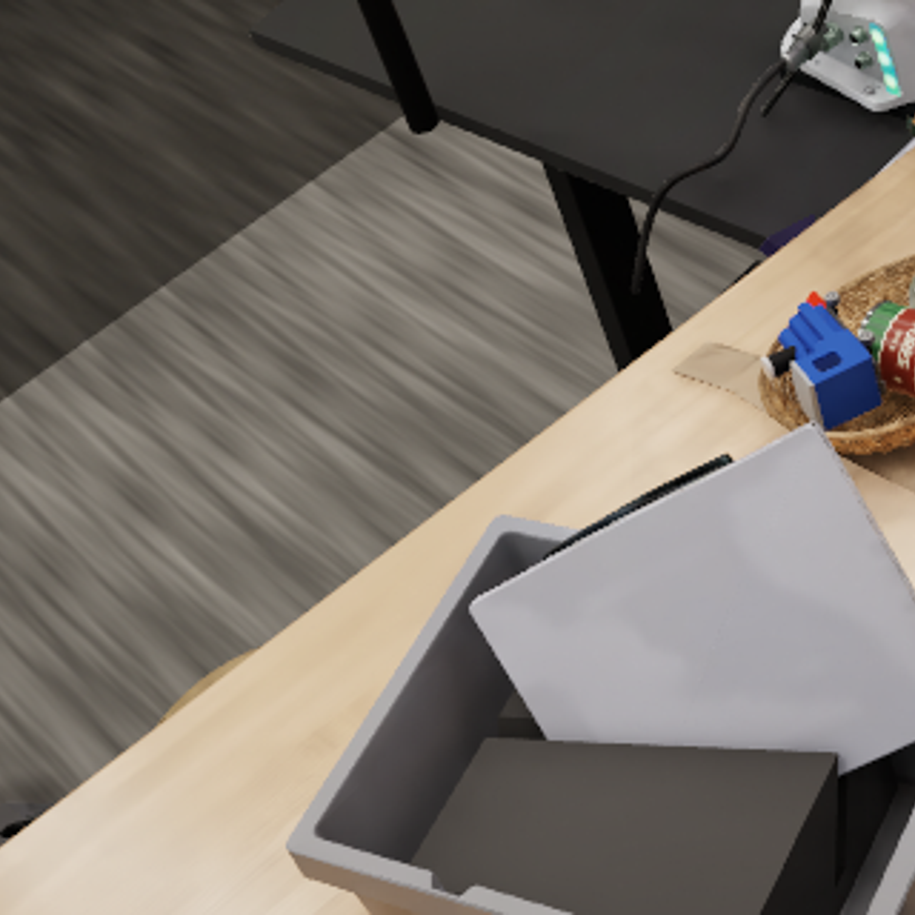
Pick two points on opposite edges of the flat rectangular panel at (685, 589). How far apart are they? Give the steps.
Physical size ≈ 17.5 cm
Endpoints: (634, 499), (777, 748)
Size in pixels = √((777 − 634)² + (748 − 499)²) = 287 px
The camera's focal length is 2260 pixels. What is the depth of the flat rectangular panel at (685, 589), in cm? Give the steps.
Depth = focal length × physical size ÷ size in pixels = 2260 × 17.5 ÷ 287 = 137.8 cm
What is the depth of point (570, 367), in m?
3.40
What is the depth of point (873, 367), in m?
1.64
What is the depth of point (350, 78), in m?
2.50
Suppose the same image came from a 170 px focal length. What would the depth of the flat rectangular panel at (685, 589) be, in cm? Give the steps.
Depth = focal length × physical size ÷ size in pixels = 170 × 17.5 ÷ 287 = 10.4 cm
